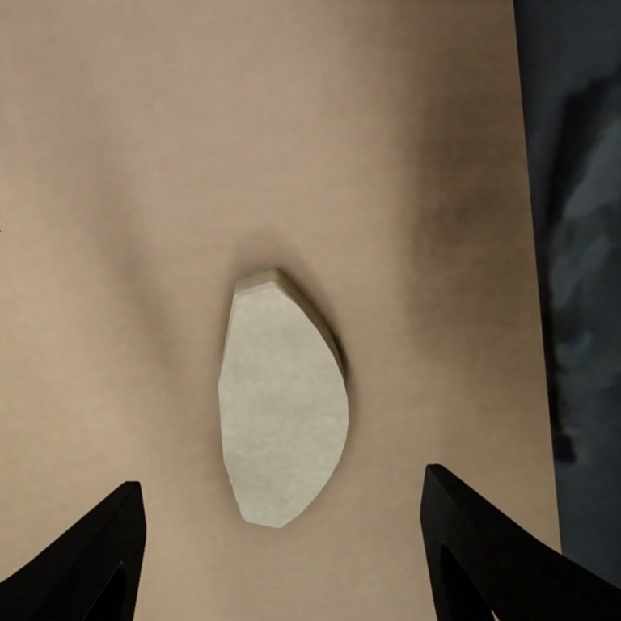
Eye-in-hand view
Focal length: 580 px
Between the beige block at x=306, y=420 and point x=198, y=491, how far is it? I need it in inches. 1.8
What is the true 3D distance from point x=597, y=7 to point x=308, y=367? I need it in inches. 3.8
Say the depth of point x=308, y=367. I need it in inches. 5.2
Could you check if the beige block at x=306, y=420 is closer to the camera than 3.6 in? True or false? False
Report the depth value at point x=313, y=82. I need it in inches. 4.6
